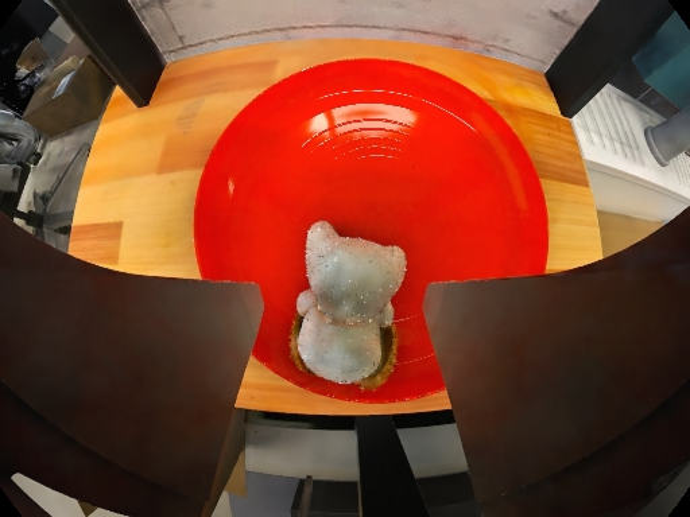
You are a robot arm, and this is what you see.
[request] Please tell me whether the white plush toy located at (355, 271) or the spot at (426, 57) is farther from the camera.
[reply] the spot at (426, 57)
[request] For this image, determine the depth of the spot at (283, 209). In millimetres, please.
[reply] 142 mm
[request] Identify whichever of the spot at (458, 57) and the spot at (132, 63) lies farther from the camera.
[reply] the spot at (458, 57)
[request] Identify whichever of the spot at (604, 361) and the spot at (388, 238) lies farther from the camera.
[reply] the spot at (388, 238)
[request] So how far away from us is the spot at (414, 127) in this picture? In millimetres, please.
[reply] 152 mm
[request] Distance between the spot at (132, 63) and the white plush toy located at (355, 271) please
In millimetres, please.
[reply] 213 mm
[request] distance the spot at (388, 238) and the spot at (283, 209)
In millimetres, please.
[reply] 55 mm
